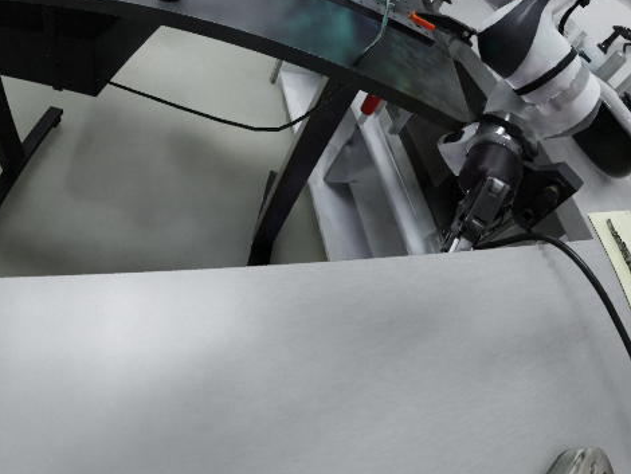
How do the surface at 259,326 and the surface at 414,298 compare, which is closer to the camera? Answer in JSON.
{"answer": "surface at 259,326"}

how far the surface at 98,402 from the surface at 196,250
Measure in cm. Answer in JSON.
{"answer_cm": 107.6}

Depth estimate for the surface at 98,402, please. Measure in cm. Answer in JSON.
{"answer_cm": 14.2}

